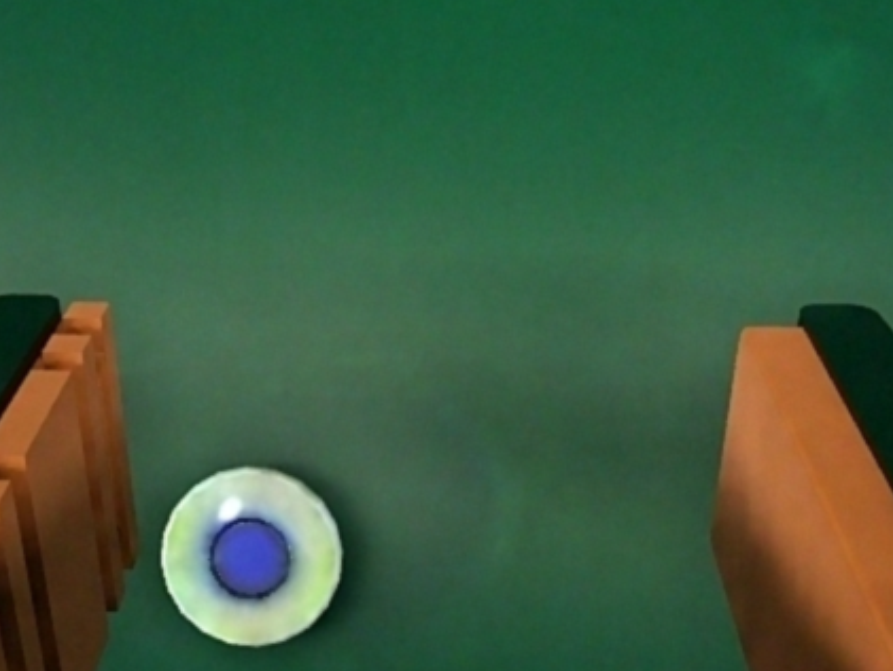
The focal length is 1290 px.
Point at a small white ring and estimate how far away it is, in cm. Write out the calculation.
Location: (253, 591)
Endpoints: (161, 555), (341, 555)
Apparent size = 341 − 161 = 180 px
True size ≈ 1.5 cm
Depth = focal length × true size / apparent size = 1290 × 1.5 / 180 = 10.8 cm
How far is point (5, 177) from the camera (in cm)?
10.5
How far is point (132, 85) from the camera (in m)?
0.104
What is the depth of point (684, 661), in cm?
10.6
